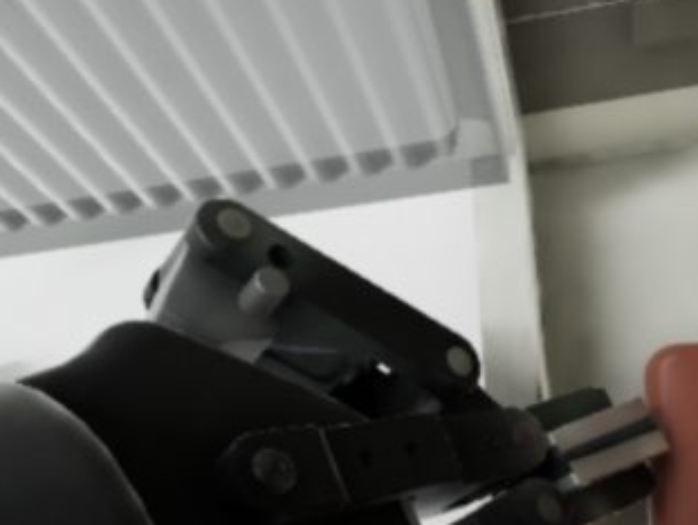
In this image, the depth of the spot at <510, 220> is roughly 22.6 centimeters.
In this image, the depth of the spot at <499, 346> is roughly 20.9 centimeters.
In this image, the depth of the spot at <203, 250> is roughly 14.8 centimeters.
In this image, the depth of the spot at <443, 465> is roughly 14.2 centimeters.
